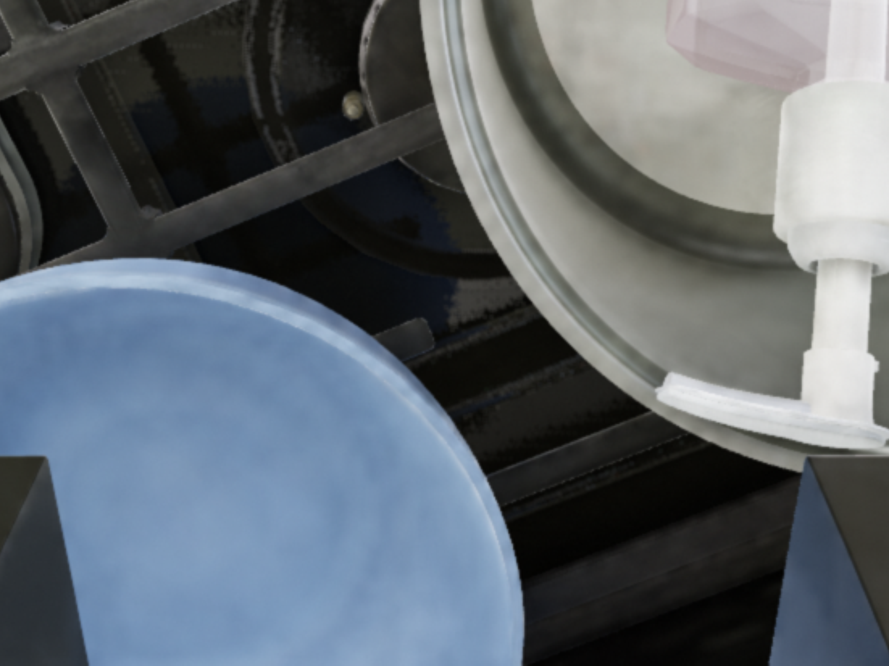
Query: In this picture, how far from the camera is the stove grate located at (57,58)?
A: 29.5 centimeters
B: 13.6 centimeters
Result: A
Query: Operator check: the stove grate located at (57,58) left or right of TCP?
A: left
B: right
Result: A
Query: how far sideways is the surface at (104,102) from the tool tip
A: right: 9.7 centimeters
B: left: 9.7 centimeters
Result: B
Query: Along the gripper's forward direction, how far do the fingertips have left to the surface at (104,102)?
A: 26.8 centimeters
B: 16.5 centimeters
Result: A
Query: please estimate depth for the surface at (162,79)
A: 36.0 centimeters
B: 20.4 centimeters
C: 63.8 centimeters
Result: A
